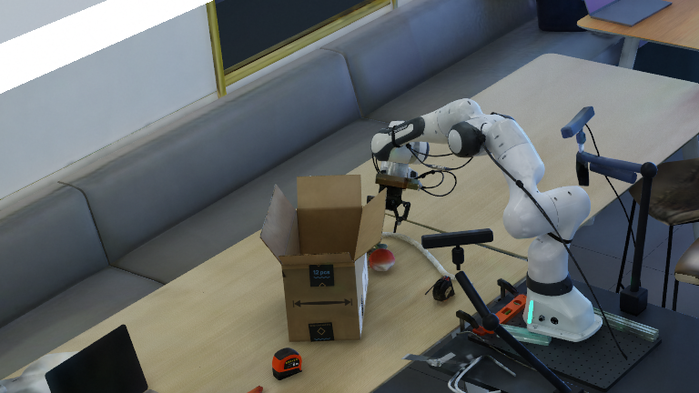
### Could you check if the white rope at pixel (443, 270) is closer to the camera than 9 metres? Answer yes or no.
Yes

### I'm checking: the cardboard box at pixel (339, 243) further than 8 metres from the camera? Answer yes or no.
No

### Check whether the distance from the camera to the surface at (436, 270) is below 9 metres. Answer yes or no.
Yes

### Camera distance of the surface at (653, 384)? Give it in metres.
3.66 metres

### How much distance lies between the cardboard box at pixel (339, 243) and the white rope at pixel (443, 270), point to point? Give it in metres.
0.34 metres

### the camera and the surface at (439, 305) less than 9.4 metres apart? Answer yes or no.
Yes

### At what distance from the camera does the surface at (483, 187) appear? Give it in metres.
4.81 metres

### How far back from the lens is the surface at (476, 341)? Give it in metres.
3.90 metres

